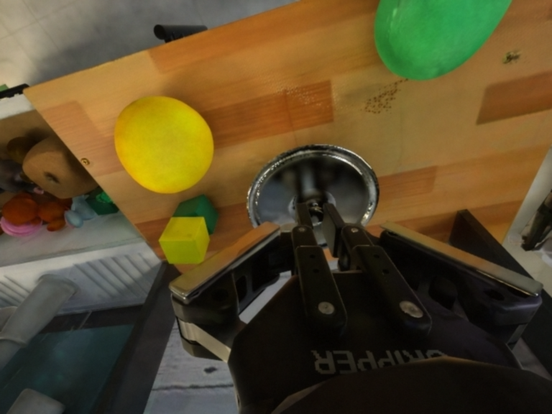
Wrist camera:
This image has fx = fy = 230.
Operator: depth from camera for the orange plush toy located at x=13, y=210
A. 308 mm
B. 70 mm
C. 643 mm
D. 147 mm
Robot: A
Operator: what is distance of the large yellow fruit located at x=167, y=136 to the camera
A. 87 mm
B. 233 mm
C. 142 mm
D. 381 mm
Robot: C
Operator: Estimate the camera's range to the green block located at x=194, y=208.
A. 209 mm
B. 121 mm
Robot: A
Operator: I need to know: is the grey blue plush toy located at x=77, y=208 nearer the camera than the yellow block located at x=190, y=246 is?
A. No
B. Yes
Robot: A
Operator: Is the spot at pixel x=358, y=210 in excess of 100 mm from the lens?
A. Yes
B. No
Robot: A
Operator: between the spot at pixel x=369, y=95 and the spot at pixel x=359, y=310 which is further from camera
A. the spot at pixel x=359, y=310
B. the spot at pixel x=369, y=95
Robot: B
